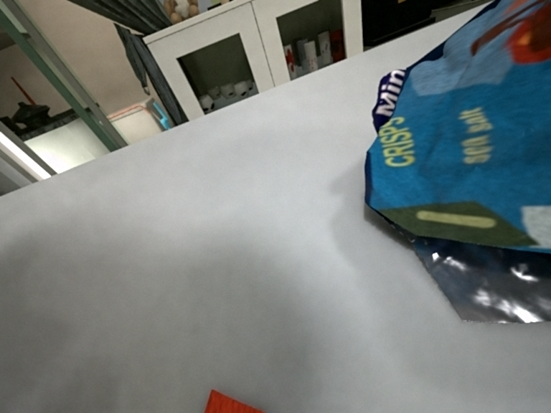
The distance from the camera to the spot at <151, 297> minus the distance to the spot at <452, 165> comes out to 5.5 centimeters.
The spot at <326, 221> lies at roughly 13.8 centimeters from the camera.
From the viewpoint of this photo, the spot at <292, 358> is 8.9 centimeters away.
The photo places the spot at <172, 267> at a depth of 15.0 centimeters.
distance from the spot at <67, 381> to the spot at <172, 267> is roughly 7.1 centimeters
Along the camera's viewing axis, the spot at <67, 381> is 11.1 centimeters out.
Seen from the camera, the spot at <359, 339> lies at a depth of 8.7 centimeters.
